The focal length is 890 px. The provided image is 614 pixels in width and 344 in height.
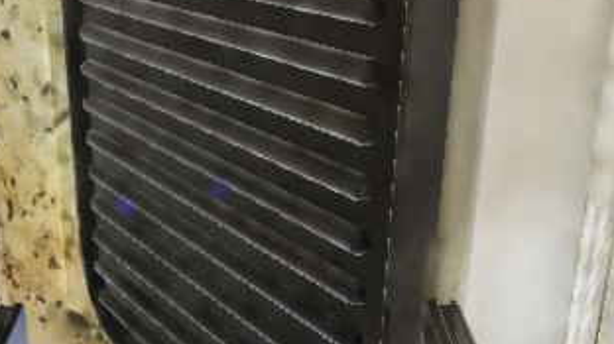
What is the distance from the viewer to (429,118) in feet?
0.729

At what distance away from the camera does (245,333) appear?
1.031 feet

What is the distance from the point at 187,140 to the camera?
1.071ft

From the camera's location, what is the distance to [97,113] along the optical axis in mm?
382

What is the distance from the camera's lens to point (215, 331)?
0.324 meters

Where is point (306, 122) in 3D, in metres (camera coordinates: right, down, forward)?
(-0.001, -0.014, 0.257)

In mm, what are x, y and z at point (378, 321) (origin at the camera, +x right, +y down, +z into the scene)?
(20, 42, 249)

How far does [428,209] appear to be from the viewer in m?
0.231

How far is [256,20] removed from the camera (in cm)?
27.6

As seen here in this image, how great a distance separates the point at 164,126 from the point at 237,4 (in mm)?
74

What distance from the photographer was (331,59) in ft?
0.794

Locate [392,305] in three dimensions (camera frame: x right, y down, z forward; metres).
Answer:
(0.022, 0.035, 0.233)

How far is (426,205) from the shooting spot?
0.230 metres
